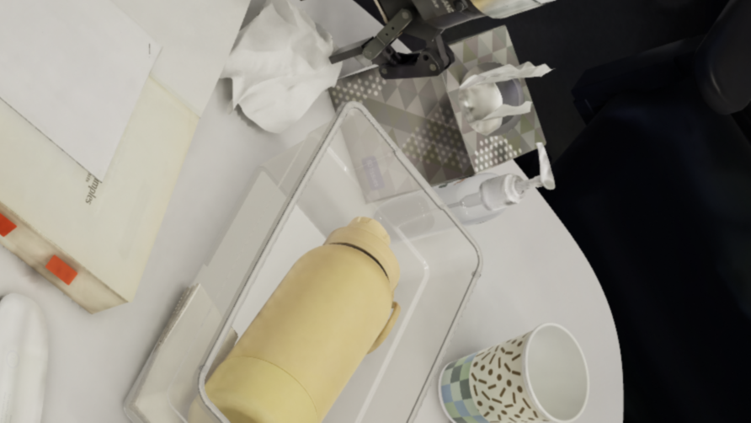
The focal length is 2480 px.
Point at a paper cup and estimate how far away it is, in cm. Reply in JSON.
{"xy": [472, 387], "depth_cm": 216.6}
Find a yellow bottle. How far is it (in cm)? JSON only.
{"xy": [333, 295], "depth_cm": 200.6}
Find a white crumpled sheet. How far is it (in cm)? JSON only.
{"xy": [261, 71], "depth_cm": 209.8}
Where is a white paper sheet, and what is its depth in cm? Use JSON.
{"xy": [24, 13], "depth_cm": 190.3}
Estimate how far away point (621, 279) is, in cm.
276.7
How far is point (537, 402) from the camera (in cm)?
211.4
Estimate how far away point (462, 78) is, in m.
2.136
